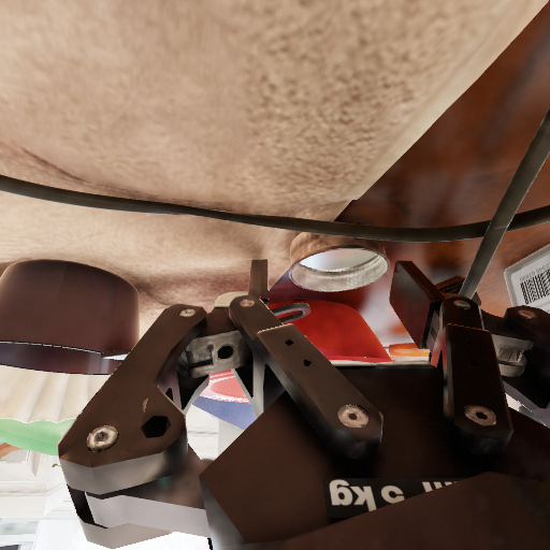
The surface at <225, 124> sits 10.2 cm from the camera.
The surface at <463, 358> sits 9.1 cm from the camera.
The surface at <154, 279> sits 19.6 cm from the camera.
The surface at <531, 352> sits 12.5 cm from the camera.
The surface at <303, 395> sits 7.9 cm from the camera.
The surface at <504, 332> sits 11.9 cm from the camera.
